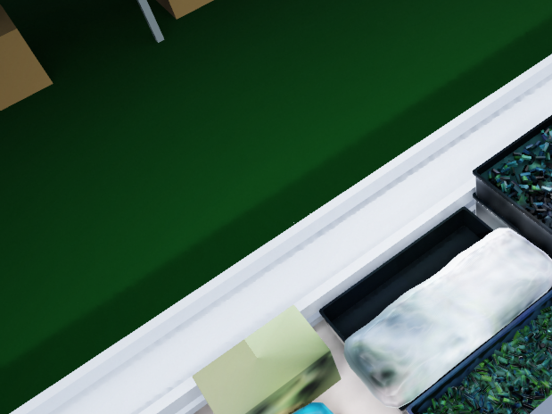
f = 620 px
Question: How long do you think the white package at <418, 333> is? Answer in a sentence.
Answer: I'd guess 16.8 inches.

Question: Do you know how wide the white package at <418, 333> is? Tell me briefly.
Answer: Looks like 6.2 inches.

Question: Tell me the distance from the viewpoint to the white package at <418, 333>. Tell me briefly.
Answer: Depth: 44.7 inches.

